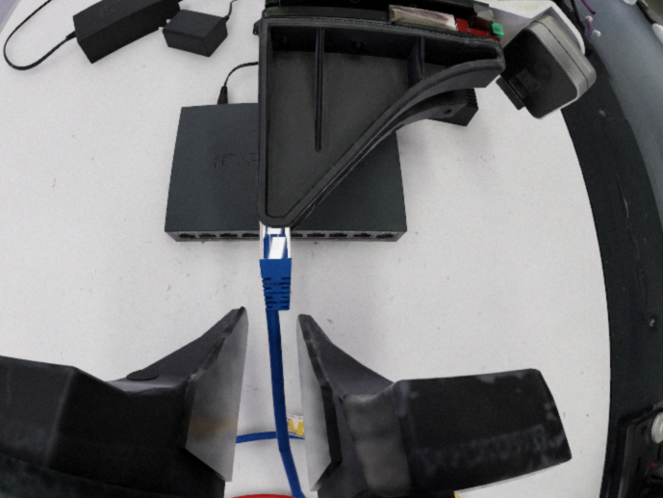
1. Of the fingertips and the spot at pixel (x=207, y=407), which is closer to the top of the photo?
The fingertips are closer to the top edge than the spot at pixel (x=207, y=407).
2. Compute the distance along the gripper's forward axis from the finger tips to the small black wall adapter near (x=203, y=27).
Roughly 9.8 in.
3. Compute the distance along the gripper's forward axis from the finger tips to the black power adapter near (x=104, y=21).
Roughly 10.5 in.
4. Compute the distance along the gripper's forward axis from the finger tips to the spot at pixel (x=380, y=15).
Roughly 2.5 in.
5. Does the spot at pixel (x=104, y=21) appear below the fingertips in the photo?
No.
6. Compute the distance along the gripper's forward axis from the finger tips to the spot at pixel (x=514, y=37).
Roughly 3.2 in.
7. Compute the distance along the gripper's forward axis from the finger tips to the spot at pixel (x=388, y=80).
Roughly 2.5 in.
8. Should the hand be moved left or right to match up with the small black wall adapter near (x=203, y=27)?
Hmm, left.
